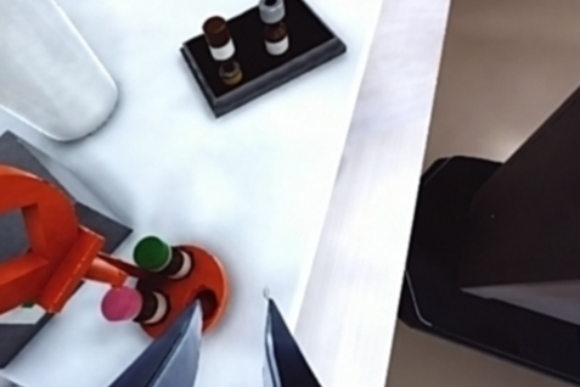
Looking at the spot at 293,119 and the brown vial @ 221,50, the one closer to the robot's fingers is the spot at 293,119.
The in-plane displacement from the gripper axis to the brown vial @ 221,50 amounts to 1.9 cm left and 9.2 cm up.
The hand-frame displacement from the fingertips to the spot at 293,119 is 3.1 cm right, 4.8 cm up and 13.6 cm forward.
